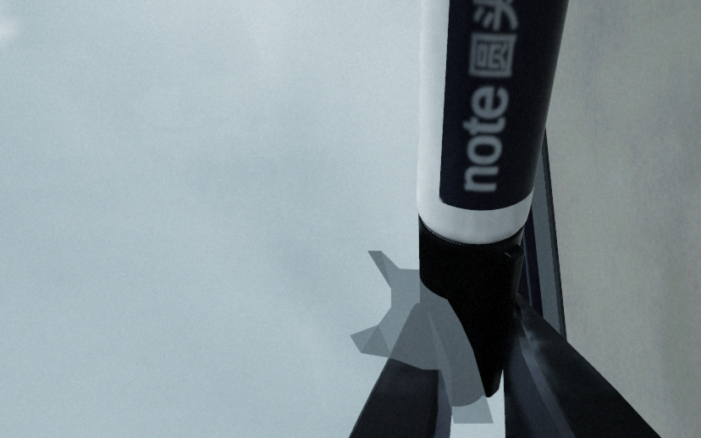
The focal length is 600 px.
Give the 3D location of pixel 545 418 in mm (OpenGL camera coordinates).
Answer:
(22, -22, -63)

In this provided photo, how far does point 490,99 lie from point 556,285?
0.616 ft

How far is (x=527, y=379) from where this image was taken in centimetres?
7.0

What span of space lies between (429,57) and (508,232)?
0.078 feet

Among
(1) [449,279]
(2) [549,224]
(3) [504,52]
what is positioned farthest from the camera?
(2) [549,224]

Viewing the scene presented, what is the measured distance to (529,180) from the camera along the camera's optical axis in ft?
0.228

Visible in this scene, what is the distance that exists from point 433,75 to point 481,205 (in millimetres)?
16

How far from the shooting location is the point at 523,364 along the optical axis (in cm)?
7.2

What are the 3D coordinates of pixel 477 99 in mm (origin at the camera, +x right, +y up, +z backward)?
(13, 12, -61)

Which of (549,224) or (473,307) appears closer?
(473,307)

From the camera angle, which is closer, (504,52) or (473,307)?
(504,52)

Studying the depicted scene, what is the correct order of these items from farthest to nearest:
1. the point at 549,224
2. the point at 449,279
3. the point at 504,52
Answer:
the point at 549,224 → the point at 449,279 → the point at 504,52

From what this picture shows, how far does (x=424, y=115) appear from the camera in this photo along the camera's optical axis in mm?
68

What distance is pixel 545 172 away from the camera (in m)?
0.228

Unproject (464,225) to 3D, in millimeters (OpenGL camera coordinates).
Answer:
(14, -1, -71)

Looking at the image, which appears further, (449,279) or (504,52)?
(449,279)

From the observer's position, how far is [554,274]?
0.762ft

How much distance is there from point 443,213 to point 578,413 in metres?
0.027

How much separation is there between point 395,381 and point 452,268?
0.018m

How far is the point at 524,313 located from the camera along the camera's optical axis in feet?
0.267

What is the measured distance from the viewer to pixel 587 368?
0.067 metres

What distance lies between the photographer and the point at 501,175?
6.7cm
